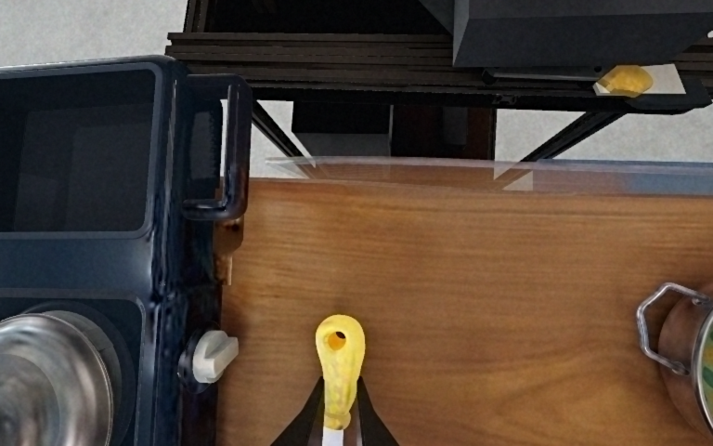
Q1. What's the length of the vector from the silver pot located at <687, 332> to the stove knob located at <215, 360>?
a) 15 cm b) 23 cm
A1. b

Q2. What's the length of the vector from the yellow handled toy knife located at <348, 365> to the spot at <188, 103>?
a) 11 cm b) 17 cm
A2. b

Q3. What's the length of the vector from the spot at <101, 228> to the spot at <654, 245>?
a) 33 cm b) 19 cm
A3. a

